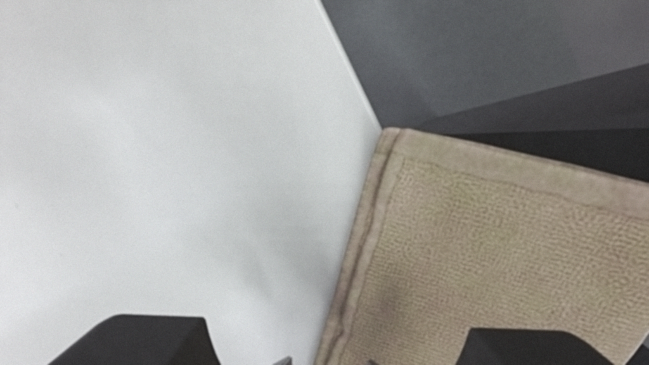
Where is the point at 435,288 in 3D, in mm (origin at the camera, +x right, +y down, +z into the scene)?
(65, 62, 136)

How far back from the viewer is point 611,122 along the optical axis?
15.2 cm

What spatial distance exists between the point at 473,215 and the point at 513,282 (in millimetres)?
44

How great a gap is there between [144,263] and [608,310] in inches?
11.47

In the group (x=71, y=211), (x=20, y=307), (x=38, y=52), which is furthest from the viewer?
(x=20, y=307)

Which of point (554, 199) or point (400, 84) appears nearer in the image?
point (554, 199)

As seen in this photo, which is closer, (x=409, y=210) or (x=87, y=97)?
(x=409, y=210)

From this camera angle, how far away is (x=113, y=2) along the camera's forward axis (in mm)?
140

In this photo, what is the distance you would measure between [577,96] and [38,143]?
484 mm

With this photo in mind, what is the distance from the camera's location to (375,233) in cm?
13.6

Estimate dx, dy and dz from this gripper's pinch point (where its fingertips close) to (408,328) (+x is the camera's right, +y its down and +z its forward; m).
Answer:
(0.050, -0.013, 0.013)

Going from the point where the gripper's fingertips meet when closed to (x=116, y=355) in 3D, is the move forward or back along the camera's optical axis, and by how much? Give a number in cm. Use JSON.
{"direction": "back", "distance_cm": 9.4}

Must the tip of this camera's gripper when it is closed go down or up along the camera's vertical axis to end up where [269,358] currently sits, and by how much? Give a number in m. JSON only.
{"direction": "down", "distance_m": 0.030}

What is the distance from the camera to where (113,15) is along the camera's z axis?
14.1cm

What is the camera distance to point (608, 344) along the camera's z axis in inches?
4.86

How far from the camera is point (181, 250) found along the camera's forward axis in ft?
0.550

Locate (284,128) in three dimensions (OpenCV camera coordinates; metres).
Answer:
(-0.024, -0.033, 0.139)

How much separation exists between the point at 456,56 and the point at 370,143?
0.892m

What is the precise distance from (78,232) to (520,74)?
1117 millimetres

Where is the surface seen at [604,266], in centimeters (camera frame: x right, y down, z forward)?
(14.3, 4.3, 11.7)

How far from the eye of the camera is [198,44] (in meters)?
0.137

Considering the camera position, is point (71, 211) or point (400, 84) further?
point (400, 84)

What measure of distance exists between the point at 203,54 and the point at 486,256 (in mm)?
201

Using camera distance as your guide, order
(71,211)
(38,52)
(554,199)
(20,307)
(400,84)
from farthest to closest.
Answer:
1. (400,84)
2. (20,307)
3. (71,211)
4. (38,52)
5. (554,199)

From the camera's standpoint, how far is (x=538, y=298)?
0.416ft

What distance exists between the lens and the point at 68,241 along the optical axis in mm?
182

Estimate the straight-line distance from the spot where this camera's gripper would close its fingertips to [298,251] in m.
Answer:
0.065
